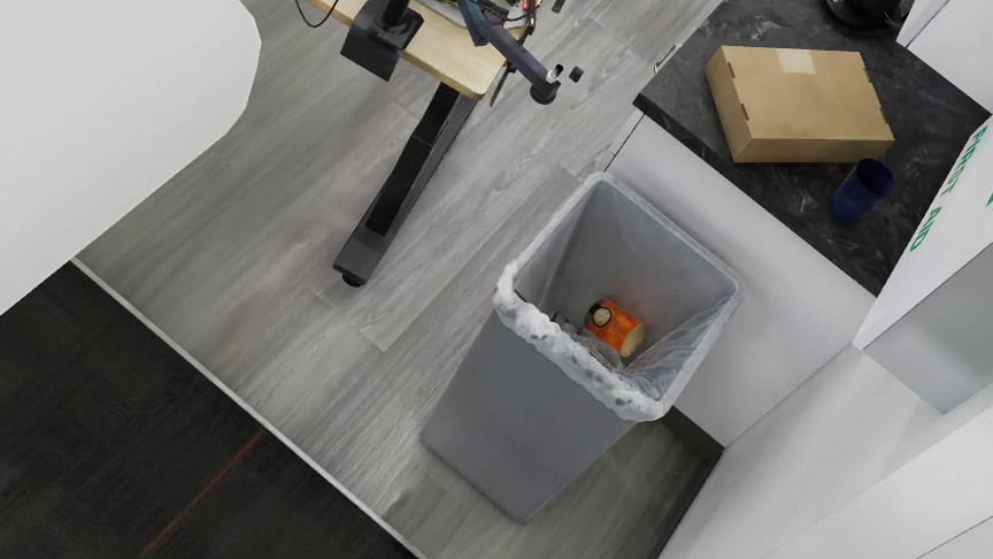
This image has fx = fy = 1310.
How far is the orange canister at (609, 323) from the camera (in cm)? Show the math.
Real span ~ 12.7 cm
Edge pixels: (589, 309), (638, 344)
Span in the image = sqrt((638 - 589)**2 + (344 - 309)**2) = 60 px
Distance from the camera = focal length * real span / span in the image = 1310 * 12.7 / 60 = 277.3 cm
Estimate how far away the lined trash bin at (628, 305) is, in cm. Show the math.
Real span ~ 37.4 cm
Edge pixels: (536, 232), (699, 362)
Span in the image = sqrt((699 - 536)**2 + (362 - 232)**2) = 208 px
Distance from the camera = focal length * real span / span in the image = 1310 * 37.4 / 208 = 235.5 cm
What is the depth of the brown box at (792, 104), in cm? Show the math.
Real span ~ 33.2 cm
Edge pixels: (716, 104), (880, 104)
Span in the image = 880 - 716 = 164 px
Distance from the camera = focal length * real span / span in the image = 1310 * 33.2 / 164 = 265.2 cm
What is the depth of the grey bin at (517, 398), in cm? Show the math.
Real span ~ 31.1 cm
Edge pixels: (454, 373), (579, 473)
Span in the image = sqrt((579 - 454)**2 + (473 - 373)**2) = 160 px
Distance from the camera = focal length * real span / span in the image = 1310 * 31.1 / 160 = 254.6 cm
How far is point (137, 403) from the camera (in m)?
2.65
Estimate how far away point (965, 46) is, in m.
2.03
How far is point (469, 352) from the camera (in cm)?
250.4
